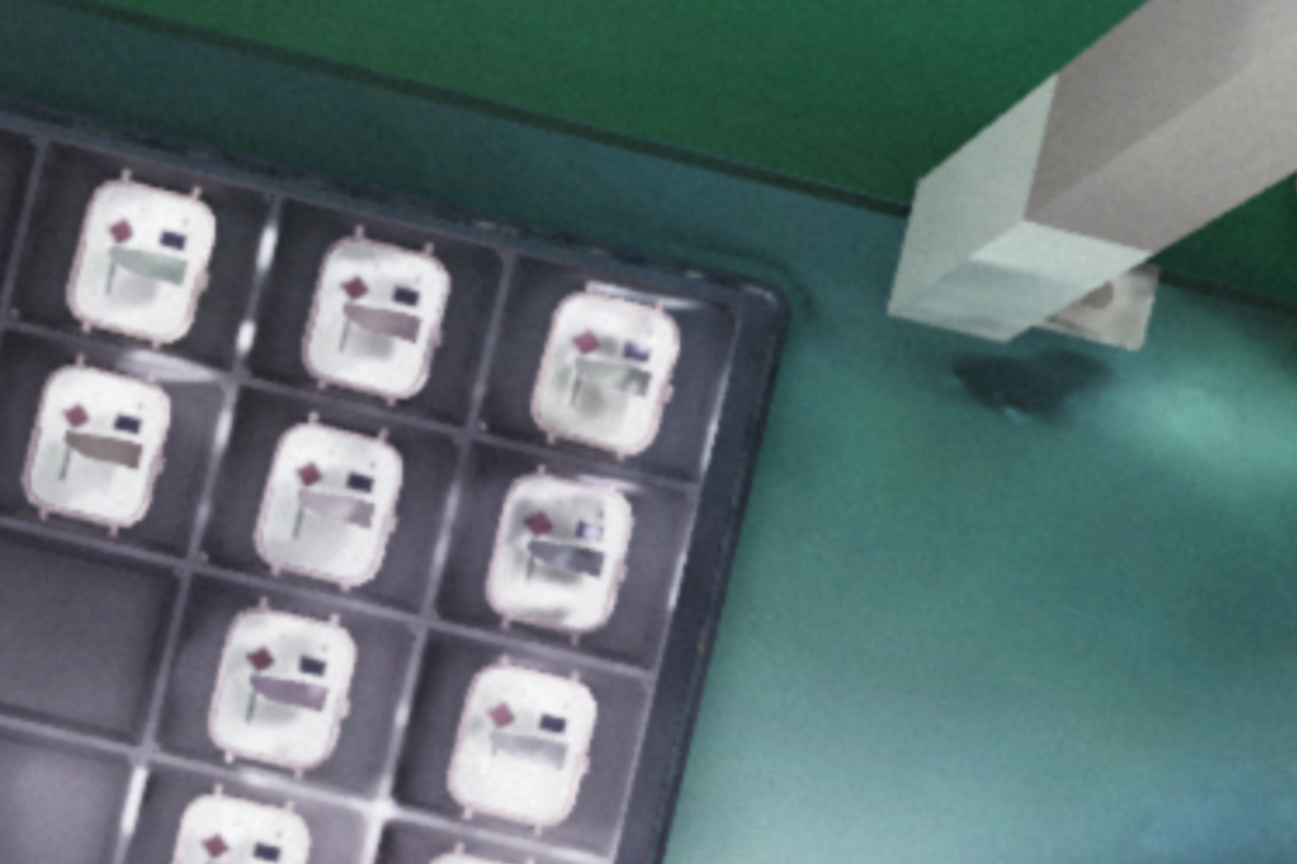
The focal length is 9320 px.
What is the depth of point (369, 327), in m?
2.86
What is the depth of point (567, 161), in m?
2.88
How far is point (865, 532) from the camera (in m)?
2.88
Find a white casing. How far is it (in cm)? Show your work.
Pixel: (393, 289)
Edges: (358, 391), (395, 246)
Size in pixels = √((395 - 358)² + (391 - 246)²) = 150 px
True size ≈ 4.7 cm
Depth = focal length × true size / size in pixels = 9320 × 4.7 / 150 = 292.0 cm
